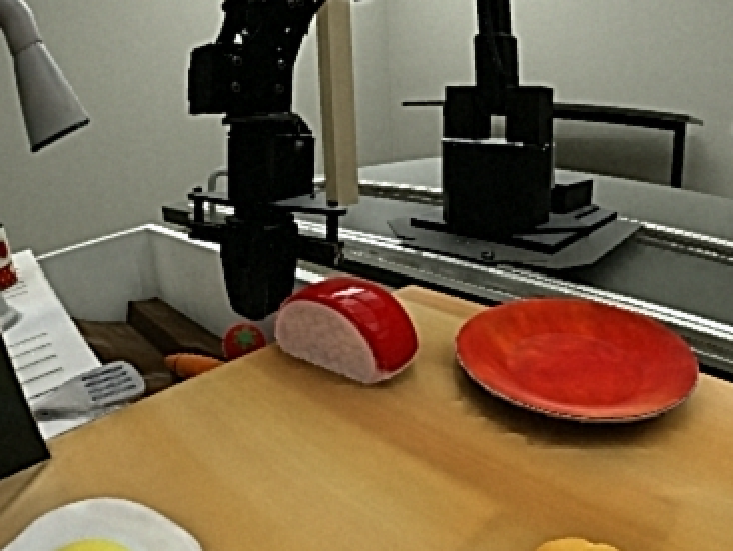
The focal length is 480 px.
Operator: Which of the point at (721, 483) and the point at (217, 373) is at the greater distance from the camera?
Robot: the point at (217, 373)
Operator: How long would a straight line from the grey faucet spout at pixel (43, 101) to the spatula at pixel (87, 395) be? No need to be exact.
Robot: 17 centimetres
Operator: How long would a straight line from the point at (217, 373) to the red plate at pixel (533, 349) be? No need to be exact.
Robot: 13 centimetres
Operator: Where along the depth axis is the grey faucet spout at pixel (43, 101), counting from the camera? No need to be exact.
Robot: 21 centimetres
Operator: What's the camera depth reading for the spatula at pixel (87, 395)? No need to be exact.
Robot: 15 centimetres
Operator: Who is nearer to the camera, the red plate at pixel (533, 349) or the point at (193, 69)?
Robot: the red plate at pixel (533, 349)
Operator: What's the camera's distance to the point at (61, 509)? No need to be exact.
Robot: 10 centimetres
